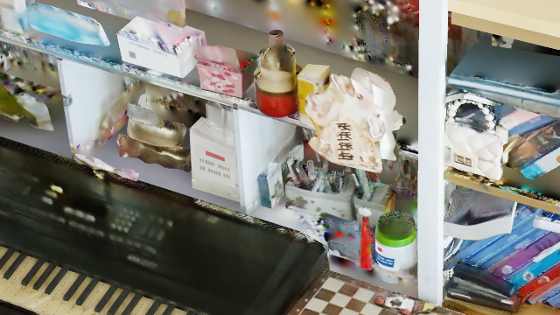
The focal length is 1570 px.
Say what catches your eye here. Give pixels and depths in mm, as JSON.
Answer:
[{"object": "white quilted handbag", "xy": [463, 155], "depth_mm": 2545}]

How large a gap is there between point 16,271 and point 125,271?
214 millimetres

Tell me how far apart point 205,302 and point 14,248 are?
407mm

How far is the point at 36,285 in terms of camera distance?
286.3cm

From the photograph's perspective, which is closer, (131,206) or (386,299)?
(386,299)

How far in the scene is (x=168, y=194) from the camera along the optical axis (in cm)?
297.5

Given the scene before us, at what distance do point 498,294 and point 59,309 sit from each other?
2.562 ft

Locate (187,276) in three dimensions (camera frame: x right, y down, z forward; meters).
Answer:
(-0.166, 0.213, 2.823)

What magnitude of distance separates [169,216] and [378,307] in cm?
45.1

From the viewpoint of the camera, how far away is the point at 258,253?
9.321ft

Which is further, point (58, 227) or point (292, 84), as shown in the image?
point (58, 227)

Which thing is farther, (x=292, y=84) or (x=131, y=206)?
(x=131, y=206)

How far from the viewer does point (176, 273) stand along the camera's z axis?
9.286 feet

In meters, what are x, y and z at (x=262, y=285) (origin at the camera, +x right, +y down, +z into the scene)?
(-0.032, 0.227, 2.785)

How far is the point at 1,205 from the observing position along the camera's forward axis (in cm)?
301.1

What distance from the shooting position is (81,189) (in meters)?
3.014

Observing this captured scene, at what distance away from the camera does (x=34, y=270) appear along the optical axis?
2889 millimetres

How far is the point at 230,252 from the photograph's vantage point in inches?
112.30
